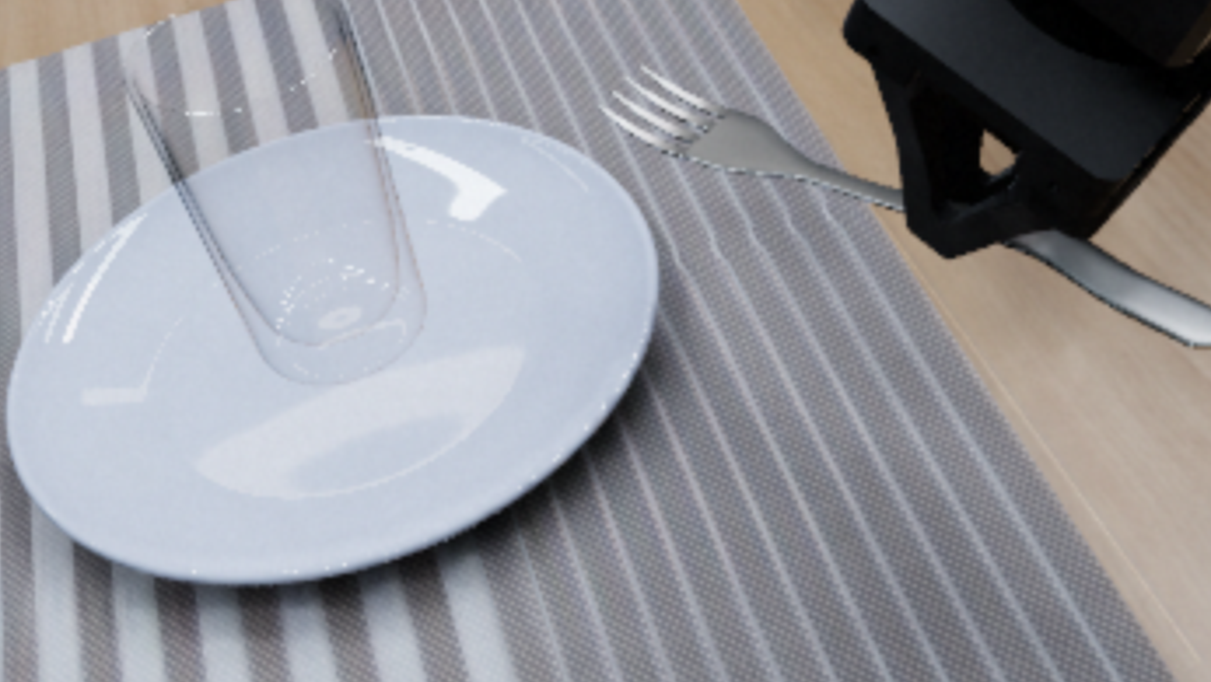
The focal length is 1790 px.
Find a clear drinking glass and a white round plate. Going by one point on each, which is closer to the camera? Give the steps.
Clear drinking glass: at (267, 215), depth ≈ 49.2 cm
White round plate: at (544, 341), depth ≈ 54.8 cm
Compare the depths: 49.2 < 54.8
Answer: clear drinking glass
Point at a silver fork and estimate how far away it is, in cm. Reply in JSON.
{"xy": [771, 155], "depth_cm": 48.8}
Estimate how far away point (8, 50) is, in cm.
73.4
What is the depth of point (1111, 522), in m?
0.47
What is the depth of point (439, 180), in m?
0.61
